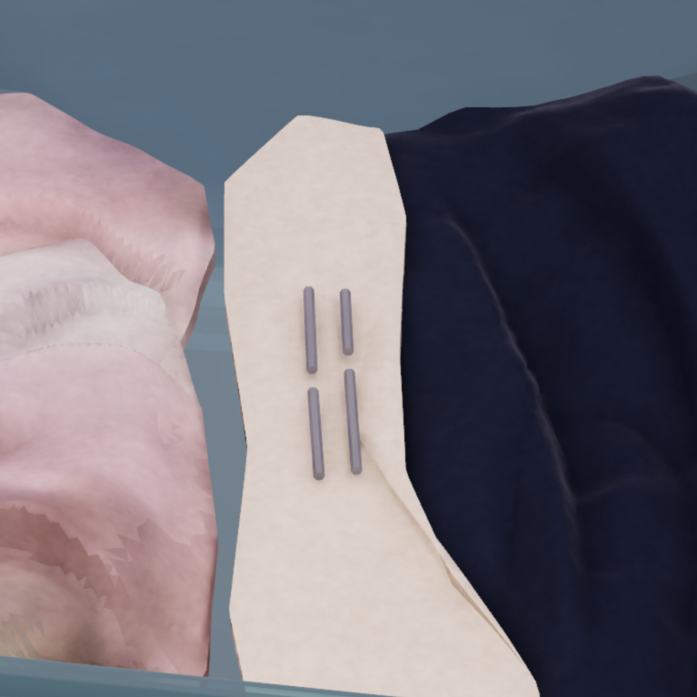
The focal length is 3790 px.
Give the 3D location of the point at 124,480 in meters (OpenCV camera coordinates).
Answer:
(-0.043, 0.025, 0.727)

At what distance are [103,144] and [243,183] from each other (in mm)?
62

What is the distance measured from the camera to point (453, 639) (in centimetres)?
68.9

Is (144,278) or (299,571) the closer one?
(299,571)

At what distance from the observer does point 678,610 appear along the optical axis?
0.700 meters

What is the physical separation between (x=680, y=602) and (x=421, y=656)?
0.168 feet

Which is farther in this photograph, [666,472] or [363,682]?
[666,472]

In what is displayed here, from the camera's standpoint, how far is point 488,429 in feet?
2.408

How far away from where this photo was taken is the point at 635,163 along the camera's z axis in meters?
0.780

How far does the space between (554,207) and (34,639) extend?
0.534 feet

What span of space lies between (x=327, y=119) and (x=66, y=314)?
3.07 inches

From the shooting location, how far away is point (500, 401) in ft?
2.429

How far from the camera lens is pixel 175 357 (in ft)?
2.549

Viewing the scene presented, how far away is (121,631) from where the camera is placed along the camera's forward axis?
708 millimetres

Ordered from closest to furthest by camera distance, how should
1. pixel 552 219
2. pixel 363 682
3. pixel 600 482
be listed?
pixel 363 682 < pixel 600 482 < pixel 552 219

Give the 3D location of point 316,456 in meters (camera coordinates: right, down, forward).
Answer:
(-0.006, 0.021, 0.721)

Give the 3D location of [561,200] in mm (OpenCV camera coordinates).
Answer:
(44, -31, 792)

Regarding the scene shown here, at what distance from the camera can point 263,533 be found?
0.708 metres

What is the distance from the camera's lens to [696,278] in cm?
76.0

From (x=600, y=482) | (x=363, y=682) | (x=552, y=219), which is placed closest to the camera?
(x=363, y=682)

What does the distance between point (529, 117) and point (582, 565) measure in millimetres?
144

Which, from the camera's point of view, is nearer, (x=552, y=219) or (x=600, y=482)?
(x=600, y=482)

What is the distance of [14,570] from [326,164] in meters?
0.140
